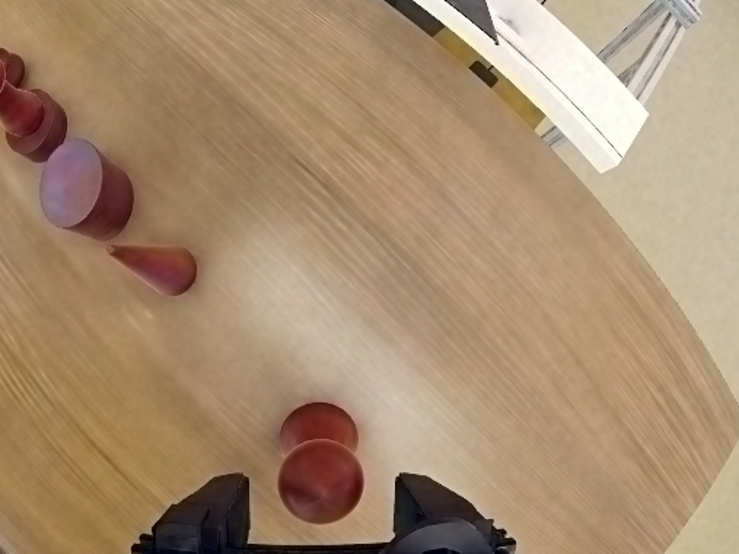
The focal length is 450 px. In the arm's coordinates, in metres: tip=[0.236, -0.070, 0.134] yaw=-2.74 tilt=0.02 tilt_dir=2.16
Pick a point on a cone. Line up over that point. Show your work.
Cone: pixel (156, 263)
Spot straight below the gripper: (316, 448)
Gap right in the image: about -0.065 m
Gap up in the image: about 0.086 m
Image right, in the arm's axes = (cos(yaw), sin(yaw)) = (cos(-2.74), sin(-2.74)) = (-0.920, -0.391)
Image up, in the arm's axes = (-sin(yaw), cos(yaw)) = (0.391, -0.920)
Move = gap right * image right + gap up * image up = -0.065 * (-0.920, -0.391) + 0.086 * (0.391, -0.920) = (0.093, -0.054) m
Goal = tip + move = (0.236, -0.070) + (0.093, -0.054) = (0.329, -0.124) m
Distance to move = sqrt(0.093^2 + (-0.054)^2) = 0.108 m
Already lined up (within 0.02 m)? 0.108 >= 0.02, so no
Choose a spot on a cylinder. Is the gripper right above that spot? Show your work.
Cylinder: pixel (88, 203)
Spot straight below the gripper: (316, 448)
Gap right in the image: about -0.101 m
Gap up in the image: about 0.113 m
Image right, in the arm's axes = (cos(yaw), sin(yaw)) = (cos(-2.74), sin(-2.74)) = (-0.920, -0.391)
Image up, in the arm's axes = (-sin(yaw), cos(yaw)) = (0.391, -0.920)
Move = gap right * image right + gap up * image up = -0.101 * (-0.920, -0.391) + 0.113 * (0.391, -0.920) = (0.137, -0.064) m
Goal = tip + move = (0.236, -0.070) + (0.137, -0.064) = (0.373, -0.134) m
Distance to move = sqrt(0.137^2 + (-0.064)^2) = 0.151 m
Lined up (within 0.02 m)? 0.151 >= 0.02, so no
